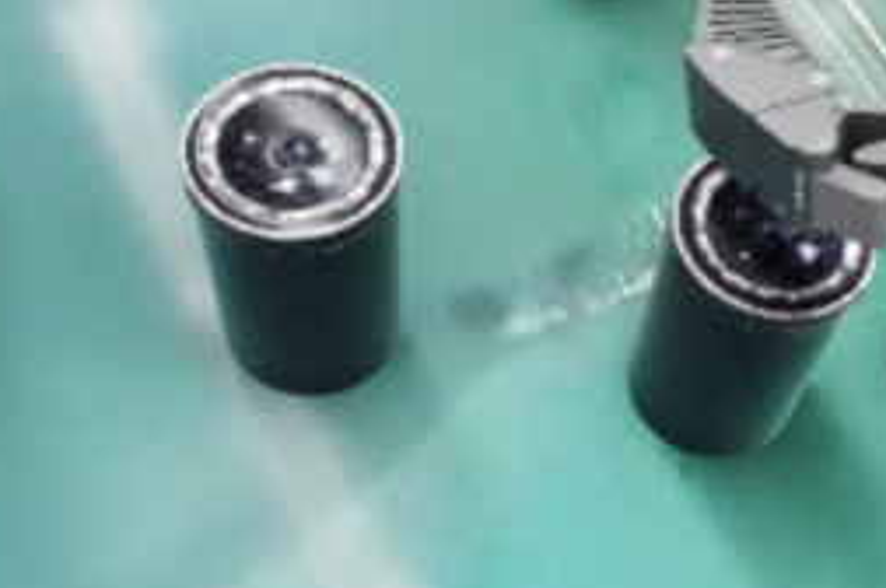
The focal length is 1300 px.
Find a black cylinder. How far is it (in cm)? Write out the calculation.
Location: (330, 194)
Endpoints: (200, 229), (402, 229)
Size in the image = 402 − 200 = 202 px
Physical size ≈ 5.8 cm
Distance from the camera = focal length × physical size ÷ size in the image = 1300 × 5.8 ÷ 202 = 37.3 cm
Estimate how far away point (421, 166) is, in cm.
49.8
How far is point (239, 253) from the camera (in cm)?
37.2
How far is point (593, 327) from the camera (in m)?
0.47
